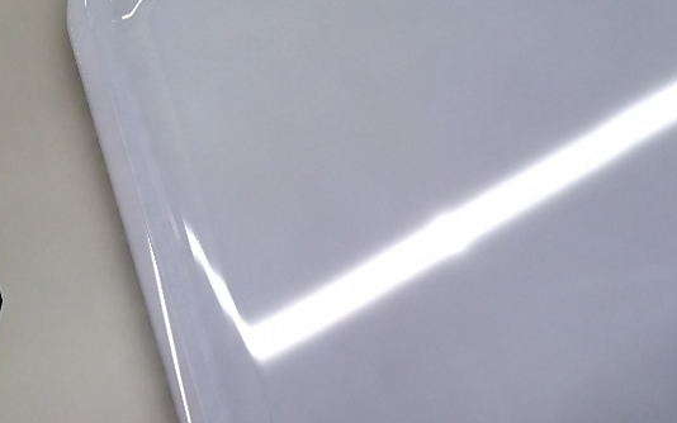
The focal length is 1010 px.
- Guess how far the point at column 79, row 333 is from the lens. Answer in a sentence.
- The picture puts the point at column 79, row 333 at a depth of 11.3 inches.
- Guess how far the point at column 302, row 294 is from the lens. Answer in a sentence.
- Along the camera's viewing axis, the point at column 302, row 294 is 11.2 inches out.
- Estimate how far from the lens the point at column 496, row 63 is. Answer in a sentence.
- The picture puts the point at column 496, row 63 at a depth of 11.6 inches.
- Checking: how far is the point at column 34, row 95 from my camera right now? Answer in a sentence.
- The point at column 34, row 95 is at a depth of 11.9 inches.
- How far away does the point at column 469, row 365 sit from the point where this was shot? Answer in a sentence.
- The camera is separated from the point at column 469, row 365 by 11.0 inches.
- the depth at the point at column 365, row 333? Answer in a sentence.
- In this image, the depth of the point at column 365, row 333 is roughly 11.1 inches.
